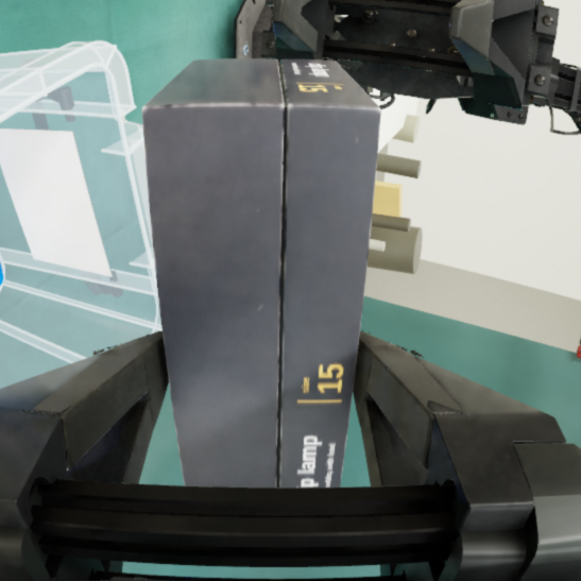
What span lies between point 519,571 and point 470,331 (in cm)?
83.1

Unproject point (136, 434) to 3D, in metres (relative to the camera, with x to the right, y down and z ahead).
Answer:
(-0.038, 0.035, 0.131)

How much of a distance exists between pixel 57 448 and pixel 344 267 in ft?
0.255

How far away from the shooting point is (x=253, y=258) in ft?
0.432

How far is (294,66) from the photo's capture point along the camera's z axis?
0.171 metres

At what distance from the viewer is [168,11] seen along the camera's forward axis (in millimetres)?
494

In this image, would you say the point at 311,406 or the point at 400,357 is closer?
the point at 400,357

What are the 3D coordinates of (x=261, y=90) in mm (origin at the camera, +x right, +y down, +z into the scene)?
(-7, -48, 128)

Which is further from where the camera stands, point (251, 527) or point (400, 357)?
point (400, 357)

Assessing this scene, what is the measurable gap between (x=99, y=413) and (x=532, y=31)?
249 millimetres

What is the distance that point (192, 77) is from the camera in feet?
0.489

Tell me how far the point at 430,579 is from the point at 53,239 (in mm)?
290

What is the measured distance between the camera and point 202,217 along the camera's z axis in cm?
12.6

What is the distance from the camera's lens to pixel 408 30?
10.79 inches

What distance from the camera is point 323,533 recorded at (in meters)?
0.080

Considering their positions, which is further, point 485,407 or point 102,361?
point 102,361

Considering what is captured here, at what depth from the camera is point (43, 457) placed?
0.080 meters

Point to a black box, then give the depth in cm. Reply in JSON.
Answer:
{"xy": [232, 183], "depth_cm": 12.2}
